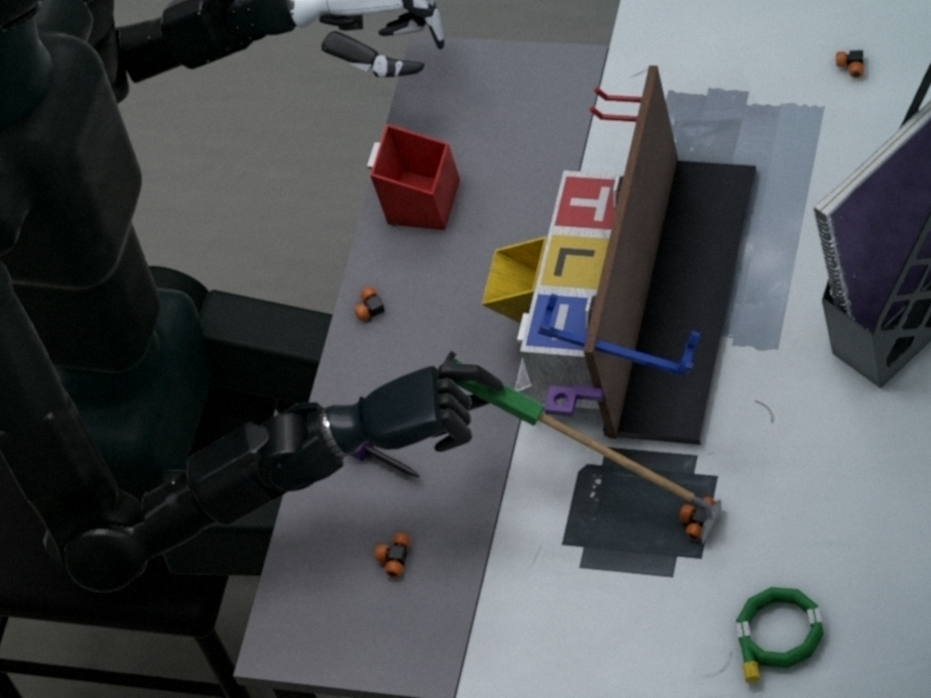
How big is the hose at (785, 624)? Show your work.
Actual span: about 8.9 cm
Opposite edges: (739, 645), (819, 609)
Span in pixels = sqrt((819 - 739)^2 + (645 - 609)^2) = 88 px
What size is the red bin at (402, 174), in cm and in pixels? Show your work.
Actual span: about 11.0 cm
Opposite edges: (398, 224), (424, 135)
Span in pixels = sqrt((424 - 398)^2 + (224 - 135)^2) = 93 px
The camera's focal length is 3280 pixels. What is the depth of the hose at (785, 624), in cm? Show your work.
Distance from the camera = focal length * actual span / span in pixels = 3280 * 8.9 / 88 = 331.7 cm
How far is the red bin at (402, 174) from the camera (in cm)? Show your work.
Distance from the camera = focal length * actual span / span in pixels = 3280 * 11.0 / 93 = 388.0 cm
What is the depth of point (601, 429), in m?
3.541
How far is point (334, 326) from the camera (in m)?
3.695
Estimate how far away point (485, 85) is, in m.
3.839
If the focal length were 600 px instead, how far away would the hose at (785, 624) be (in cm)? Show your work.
Distance from the camera = focal length * actual span / span in pixels = 600 * 8.9 / 88 = 60.7 cm
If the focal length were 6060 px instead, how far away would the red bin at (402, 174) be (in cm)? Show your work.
Distance from the camera = focal length * actual span / span in pixels = 6060 * 11.0 / 93 = 716.8 cm
